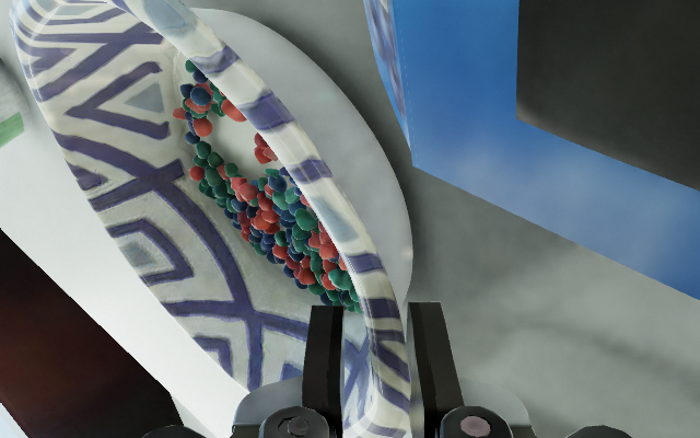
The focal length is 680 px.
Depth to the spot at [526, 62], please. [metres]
0.066 meters.
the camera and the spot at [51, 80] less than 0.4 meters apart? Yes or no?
Yes.
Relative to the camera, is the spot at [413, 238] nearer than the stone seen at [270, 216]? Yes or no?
Yes.
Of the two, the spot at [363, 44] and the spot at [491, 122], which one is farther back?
The spot at [363, 44].
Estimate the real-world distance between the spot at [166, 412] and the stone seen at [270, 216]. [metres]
1.812 meters.
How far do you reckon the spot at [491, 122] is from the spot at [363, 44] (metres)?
0.077 meters.
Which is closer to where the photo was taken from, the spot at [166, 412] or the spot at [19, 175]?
The spot at [19, 175].
